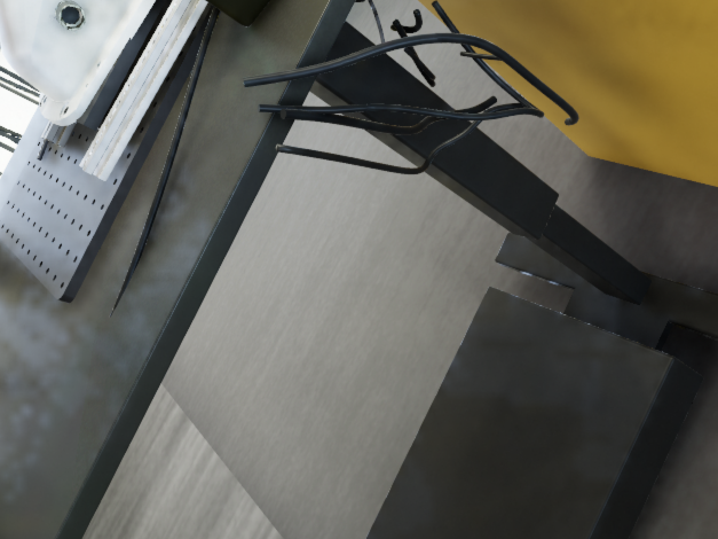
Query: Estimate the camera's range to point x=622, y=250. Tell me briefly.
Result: Close to 4.9 ft.
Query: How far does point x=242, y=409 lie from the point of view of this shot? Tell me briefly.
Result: Roughly 7.2 ft.
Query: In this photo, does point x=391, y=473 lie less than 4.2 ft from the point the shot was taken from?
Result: Nope.
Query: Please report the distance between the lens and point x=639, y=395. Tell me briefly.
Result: It's roughly 3.8 ft from the lens.
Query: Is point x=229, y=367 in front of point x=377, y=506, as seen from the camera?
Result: Nope.
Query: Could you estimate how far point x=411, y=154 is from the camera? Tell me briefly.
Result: I'd estimate 2.5 ft.
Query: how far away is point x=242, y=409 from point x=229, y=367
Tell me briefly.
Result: 0.6 ft
